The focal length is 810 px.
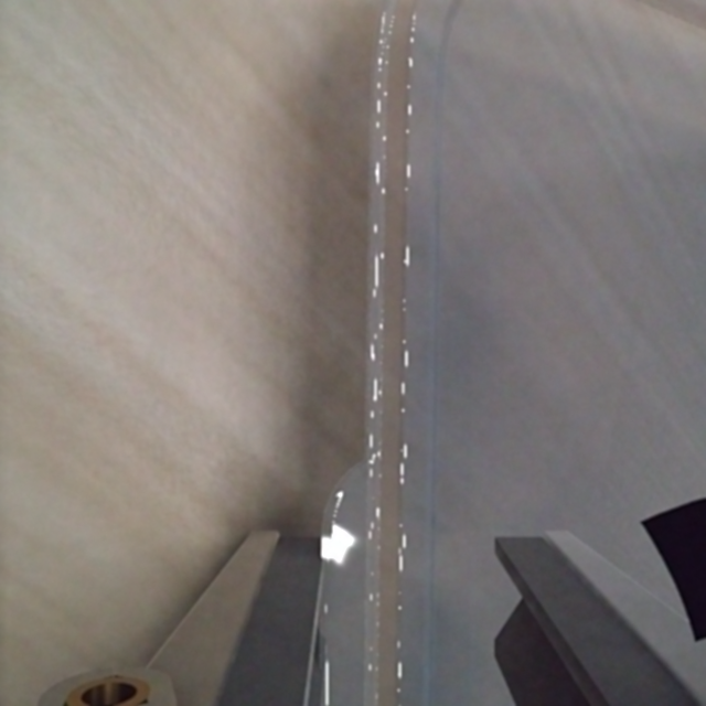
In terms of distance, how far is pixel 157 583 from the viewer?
12.2 cm

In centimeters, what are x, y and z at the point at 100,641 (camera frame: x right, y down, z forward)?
(-3.6, 4.2, 11.7)

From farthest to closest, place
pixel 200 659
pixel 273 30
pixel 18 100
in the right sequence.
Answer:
pixel 273 30 → pixel 18 100 → pixel 200 659

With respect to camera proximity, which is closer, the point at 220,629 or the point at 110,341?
the point at 220,629

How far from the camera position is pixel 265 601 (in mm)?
99

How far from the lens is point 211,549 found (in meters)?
0.13

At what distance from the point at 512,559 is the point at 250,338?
53mm

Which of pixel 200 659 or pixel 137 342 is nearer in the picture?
pixel 200 659

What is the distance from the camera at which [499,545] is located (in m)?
0.13

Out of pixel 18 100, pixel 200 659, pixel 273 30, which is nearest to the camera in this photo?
pixel 200 659

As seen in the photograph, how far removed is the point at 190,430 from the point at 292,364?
2.1 cm

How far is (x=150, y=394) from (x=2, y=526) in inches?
1.06

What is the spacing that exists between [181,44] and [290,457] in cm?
6.7

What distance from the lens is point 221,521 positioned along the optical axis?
0.13 metres

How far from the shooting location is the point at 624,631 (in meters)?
0.09

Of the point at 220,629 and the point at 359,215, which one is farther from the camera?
the point at 359,215

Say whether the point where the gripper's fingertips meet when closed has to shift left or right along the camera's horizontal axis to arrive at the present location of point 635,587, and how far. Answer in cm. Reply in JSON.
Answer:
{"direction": "right", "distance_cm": 2.6}

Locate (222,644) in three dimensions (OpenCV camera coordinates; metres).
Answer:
(-0.013, 0.030, 0.083)

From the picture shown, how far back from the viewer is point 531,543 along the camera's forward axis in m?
0.12

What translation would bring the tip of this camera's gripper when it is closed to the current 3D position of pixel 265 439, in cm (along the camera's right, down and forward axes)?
(-2.3, -2.5, 0.4)

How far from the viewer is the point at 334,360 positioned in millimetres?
142

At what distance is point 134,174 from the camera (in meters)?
0.12

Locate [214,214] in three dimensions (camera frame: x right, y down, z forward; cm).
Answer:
(-2.2, -2.2, 12.7)

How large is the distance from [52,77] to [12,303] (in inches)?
1.25

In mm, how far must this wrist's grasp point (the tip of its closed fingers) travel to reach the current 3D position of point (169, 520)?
40

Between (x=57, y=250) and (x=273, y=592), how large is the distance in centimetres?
5.5
